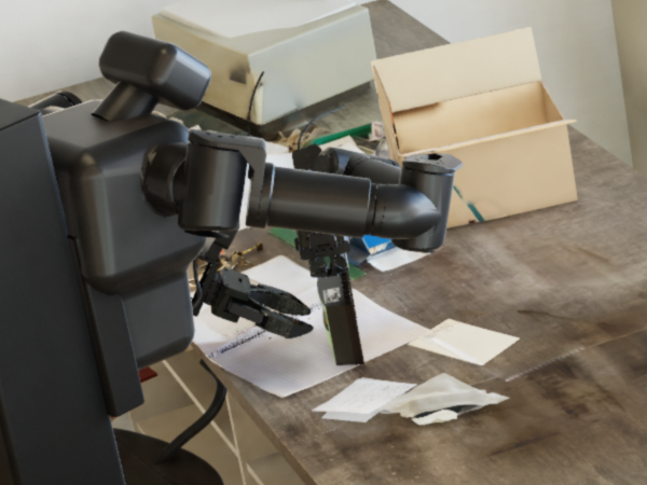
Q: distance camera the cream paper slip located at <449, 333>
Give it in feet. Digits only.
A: 14.6
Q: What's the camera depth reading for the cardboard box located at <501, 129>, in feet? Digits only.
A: 16.4
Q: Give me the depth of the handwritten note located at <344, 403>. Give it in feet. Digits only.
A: 13.9
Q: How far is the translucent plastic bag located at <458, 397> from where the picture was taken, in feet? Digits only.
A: 13.7
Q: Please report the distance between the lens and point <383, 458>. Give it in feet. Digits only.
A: 13.4
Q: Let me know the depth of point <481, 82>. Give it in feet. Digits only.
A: 16.3
